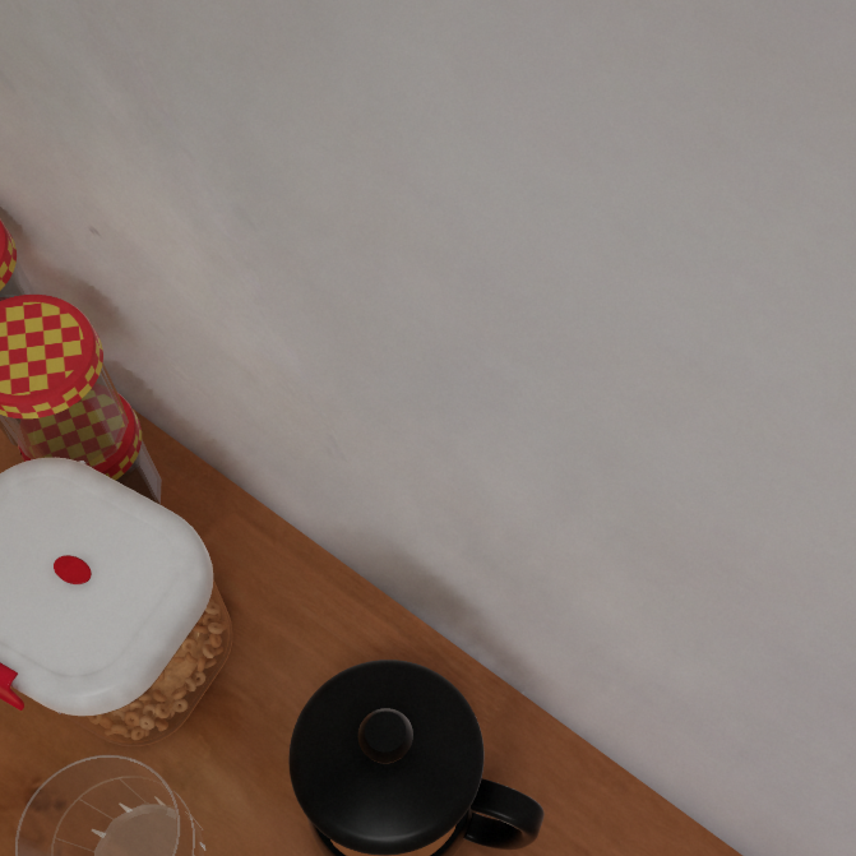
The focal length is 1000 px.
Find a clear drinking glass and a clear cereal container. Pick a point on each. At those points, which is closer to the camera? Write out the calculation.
Clear drinking glass: at (118, 837), depth ≈ 65.4 cm
Clear cereal container: at (91, 595), depth ≈ 57.9 cm
Depths: 57.9 < 65.4
Answer: clear cereal container
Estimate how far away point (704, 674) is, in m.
0.500
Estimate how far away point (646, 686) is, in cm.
56.3
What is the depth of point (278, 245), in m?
0.435
